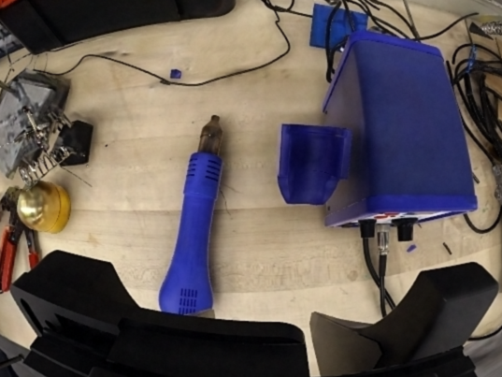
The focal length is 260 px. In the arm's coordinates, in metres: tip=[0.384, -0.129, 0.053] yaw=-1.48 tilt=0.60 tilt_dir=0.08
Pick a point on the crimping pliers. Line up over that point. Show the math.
Crimping pliers: pixel (8, 202)
Going straight down, the gripper lands at: (261, 285)
Offset right in the image: about -0.402 m
Offset up in the image: about 0.056 m
Image right, in the arm's axes = (cos(yaw), sin(yaw)) = (cos(-1.48), sin(-1.48)) = (0.091, -0.996)
Image up, in the arm's axes = (-sin(yaw), cos(yaw)) = (0.996, 0.091)
Move = offset right * image right + offset up * image up = -0.402 * (0.091, -0.996) + 0.056 * (0.996, 0.091) = (0.019, 0.405) m
New position = tip + move = (0.384, -0.129) + (0.019, 0.405) = (0.403, 0.276) m
Distance to move = sqrt(0.019^2 + 0.405^2) = 0.405 m
Lined up before the move (within 0.02 m)? 0.405 >= 0.02, so no
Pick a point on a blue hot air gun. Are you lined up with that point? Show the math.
Blue hot air gun: pixel (189, 287)
Going straight down, the gripper lands at: (261, 285)
Offset right in the image: about -0.069 m
Offset up in the image: about -0.001 m
Image right, in the arm's axes = (cos(yaw), sin(yaw)) = (cos(-1.48), sin(-1.48)) = (0.091, -0.996)
Image up, in the arm's axes = (-sin(yaw), cos(yaw)) = (0.996, 0.091)
Move = offset right * image right + offset up * image up = -0.069 * (0.091, -0.996) + (-0.001) * (0.996, 0.091) = (-0.007, 0.069) m
New position = tip + move = (0.384, -0.129) + (-0.007, 0.069) = (0.377, -0.060) m
Distance to move = sqrt((-0.007)^2 + 0.069^2) = 0.069 m
Lined up (within 0.02 m)? 0.069 >= 0.02, so no
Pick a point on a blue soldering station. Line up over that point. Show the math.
Blue soldering station: pixel (365, 148)
Going straight down, the gripper lands at: (261, 285)
Offset right in the image: about 0.067 m
Offset up in the image: about 0.111 m
Image right, in the arm's axes = (cos(yaw), sin(yaw)) = (cos(-1.48), sin(-1.48)) = (0.091, -0.996)
Image up, in the arm's axes = (-sin(yaw), cos(yaw)) = (0.996, 0.091)
Move = offset right * image right + offset up * image up = 0.067 * (0.091, -0.996) + 0.111 * (0.996, 0.091) = (0.117, -0.057) m
New position = tip + move = (0.384, -0.129) + (0.117, -0.057) = (0.501, -0.186) m
Distance to move = sqrt(0.117^2 + (-0.057)^2) = 0.130 m
Lined up before the move (within 0.02 m)? 0.130 >= 0.02, so no
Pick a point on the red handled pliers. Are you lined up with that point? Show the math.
Red handled pliers: pixel (10, 267)
Going straight down, the gripper lands at: (261, 285)
Offset right in the image: about -0.377 m
Offset up in the image: about -0.042 m, after correcting for the viewing angle (in raw pixels, the point is above the landing spot)
Image right, in the arm's axes = (cos(yaw), sin(yaw)) = (cos(-1.48), sin(-1.48)) = (0.091, -0.996)
Image up, in the arm's axes = (-sin(yaw), cos(yaw)) = (0.996, 0.091)
Move = offset right * image right + offset up * image up = -0.377 * (0.091, -0.996) + (-0.042) * (0.996, 0.091) = (-0.076, 0.372) m
New position = tip + move = (0.384, -0.129) + (-0.076, 0.372) = (0.308, 0.243) m
Distance to move = sqrt((-0.076)^2 + 0.372^2) = 0.380 m
Lined up (within 0.02 m)? 0.380 >= 0.02, so no
